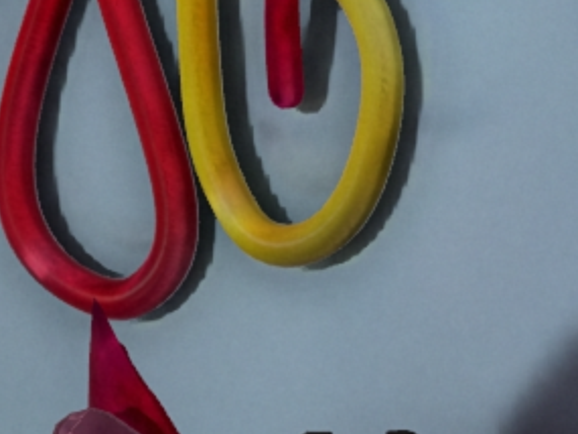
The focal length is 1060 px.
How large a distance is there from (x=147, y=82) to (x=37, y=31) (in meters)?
0.03

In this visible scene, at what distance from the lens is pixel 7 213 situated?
22.8 cm

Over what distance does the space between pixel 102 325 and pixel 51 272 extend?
10.3 cm

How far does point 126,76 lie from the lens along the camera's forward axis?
219mm

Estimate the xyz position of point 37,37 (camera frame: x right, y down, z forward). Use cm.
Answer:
(-5.5, -3.9, 23.3)

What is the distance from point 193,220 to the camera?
211 millimetres

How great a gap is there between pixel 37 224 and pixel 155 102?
0.04 m

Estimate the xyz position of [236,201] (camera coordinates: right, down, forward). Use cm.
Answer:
(-1.0, -0.3, 20.2)

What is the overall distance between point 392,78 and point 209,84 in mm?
39

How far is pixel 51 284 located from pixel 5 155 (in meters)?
0.03

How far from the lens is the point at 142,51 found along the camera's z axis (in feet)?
0.72

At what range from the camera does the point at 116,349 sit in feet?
0.39

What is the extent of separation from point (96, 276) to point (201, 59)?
0.05 metres

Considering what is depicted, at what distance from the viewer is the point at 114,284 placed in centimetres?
21.4

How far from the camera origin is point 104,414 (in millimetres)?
114

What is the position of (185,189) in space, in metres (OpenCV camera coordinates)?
(-0.020, -0.006, 0.211)

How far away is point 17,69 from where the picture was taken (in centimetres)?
23.3

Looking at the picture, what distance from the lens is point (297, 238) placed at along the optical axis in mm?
195
